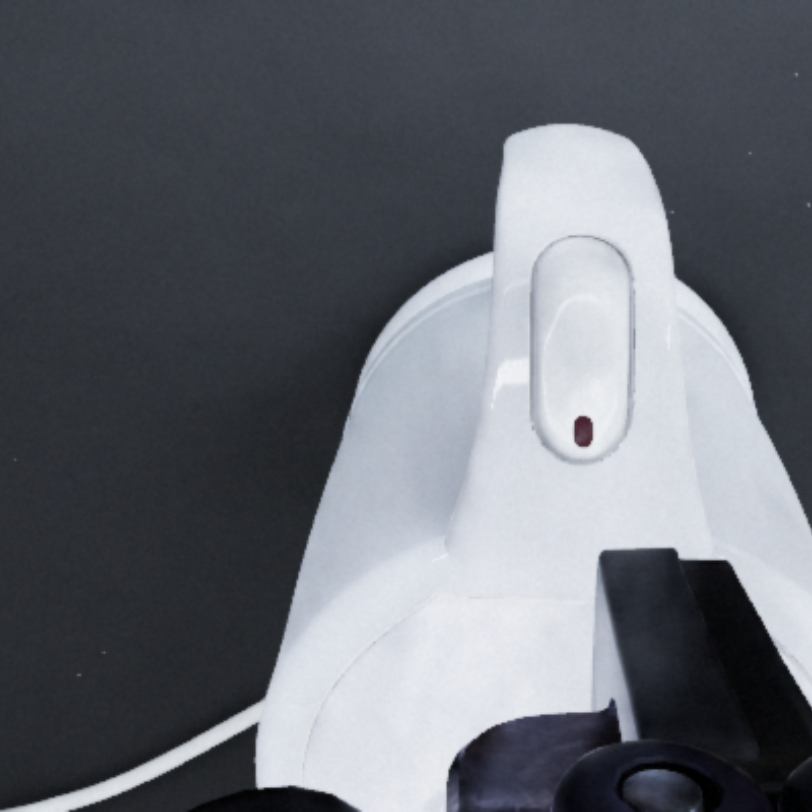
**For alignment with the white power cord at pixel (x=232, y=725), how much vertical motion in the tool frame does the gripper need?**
16.5 centimeters down

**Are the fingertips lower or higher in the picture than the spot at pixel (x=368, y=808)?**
Higher

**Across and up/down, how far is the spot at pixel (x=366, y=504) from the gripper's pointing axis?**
4.4 centimeters to the left and 2.3 centimeters down

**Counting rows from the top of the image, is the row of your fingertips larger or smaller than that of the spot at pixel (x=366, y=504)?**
Larger

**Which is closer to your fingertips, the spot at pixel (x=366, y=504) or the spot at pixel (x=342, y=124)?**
The spot at pixel (x=366, y=504)

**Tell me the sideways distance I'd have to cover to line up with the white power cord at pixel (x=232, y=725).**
12.3 centimeters to the left

